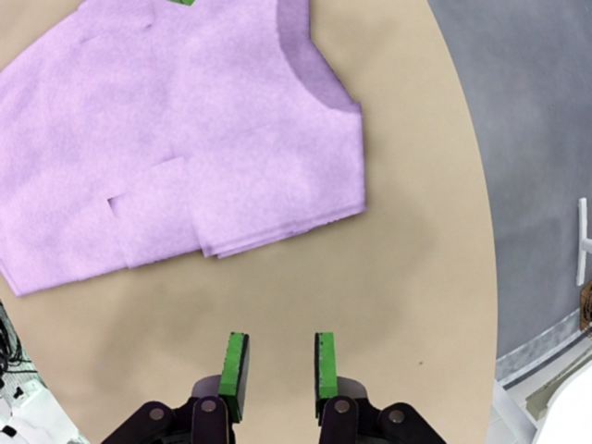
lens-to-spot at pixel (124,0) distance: 7.4 in.
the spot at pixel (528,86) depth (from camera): 40.4 in.
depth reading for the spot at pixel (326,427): 3.1 in.
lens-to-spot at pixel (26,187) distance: 8.0 in.
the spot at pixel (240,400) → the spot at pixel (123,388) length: 10.9 in.
